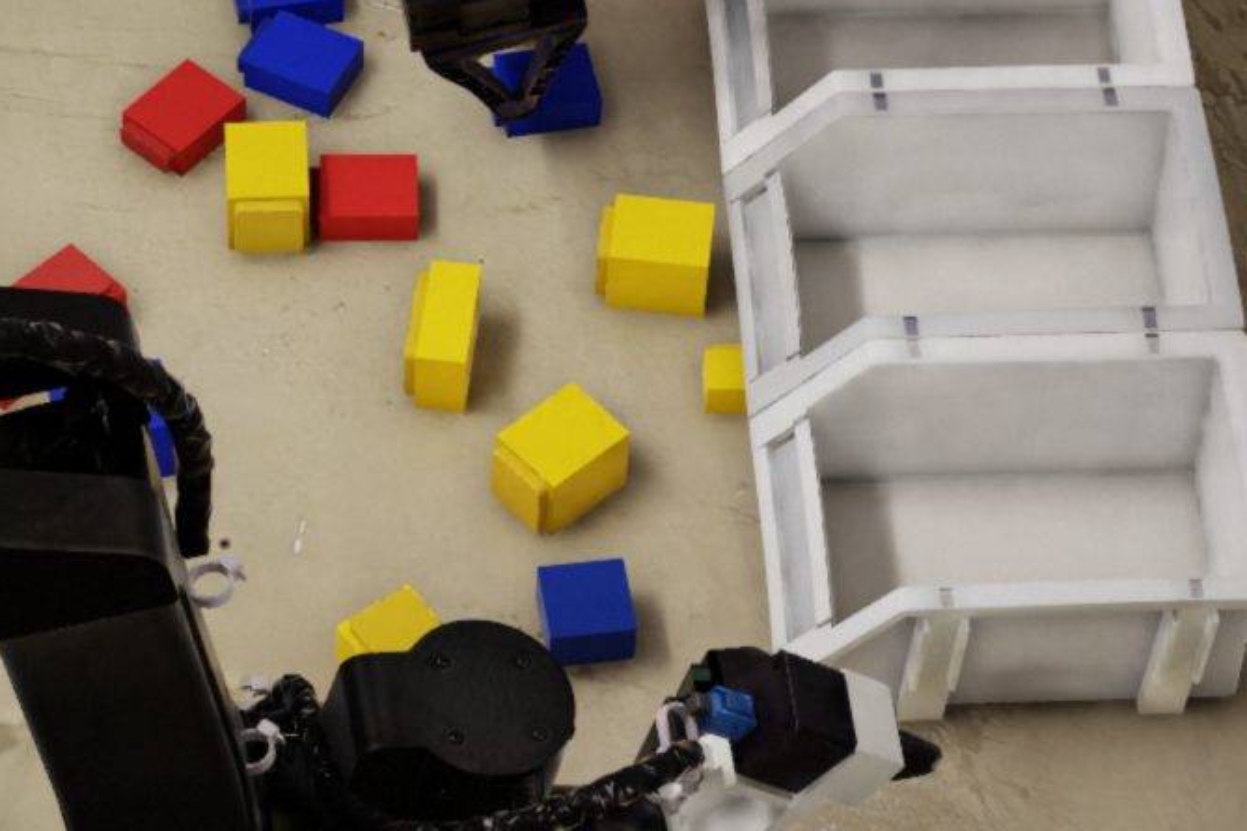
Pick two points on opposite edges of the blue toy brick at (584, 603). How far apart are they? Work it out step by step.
True size ≈ 3.7 cm
Endpoints: (579, 563), (593, 663)
Apparent size = √((593 - 579)² + (663 - 563)²) = 101 px
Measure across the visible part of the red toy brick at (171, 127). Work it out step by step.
True size ≈ 4.6 cm
Endpoints: (138, 156), (224, 84)
Apparent size = √((224 - 138)² + (156 - 84)²) = 112 px
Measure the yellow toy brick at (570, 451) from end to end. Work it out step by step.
True size ≈ 5.3 cm
Endpoints: (501, 502), (614, 420)
Apparent size = √((614 - 501)² + (502 - 420)²) = 140 px
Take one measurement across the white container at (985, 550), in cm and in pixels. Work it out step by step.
True size ≈ 18.8 cm
Endpoints: (738, 315), (1233, 263)
Apparent size = √((1233 - 738)² + (315 - 263)²) = 498 px
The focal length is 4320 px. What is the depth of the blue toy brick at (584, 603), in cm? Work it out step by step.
Distance = focal length · true size / apparent size = 4320 · 3.7 / 101 = 158.3 cm
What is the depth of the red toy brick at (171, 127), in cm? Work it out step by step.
Distance = focal length · true size / apparent size = 4320 · 4.6 / 112 = 177.4 cm
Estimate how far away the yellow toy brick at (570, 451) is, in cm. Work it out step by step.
Distance = focal length · true size / apparent size = 4320 · 5.3 / 140 = 163.5 cm
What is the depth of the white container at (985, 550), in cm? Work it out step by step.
Distance = focal length · true size / apparent size = 4320 · 18.8 / 498 = 163.1 cm
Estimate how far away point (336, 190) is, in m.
1.704
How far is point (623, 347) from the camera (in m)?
1.680
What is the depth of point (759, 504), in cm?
159.7
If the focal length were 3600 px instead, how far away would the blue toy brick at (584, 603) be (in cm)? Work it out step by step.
Distance = focal length · true size / apparent size = 3600 · 3.7 / 101 = 131.9 cm
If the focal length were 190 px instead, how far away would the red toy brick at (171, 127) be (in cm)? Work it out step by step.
Distance = focal length · true size / apparent size = 190 · 4.6 / 112 = 7.8 cm
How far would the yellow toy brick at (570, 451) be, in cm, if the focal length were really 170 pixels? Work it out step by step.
Distance = focal length · true size / apparent size = 170 · 5.3 / 140 = 6.4 cm
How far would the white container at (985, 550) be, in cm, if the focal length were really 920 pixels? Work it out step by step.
Distance = focal length · true size / apparent size = 920 · 18.8 / 498 = 34.7 cm
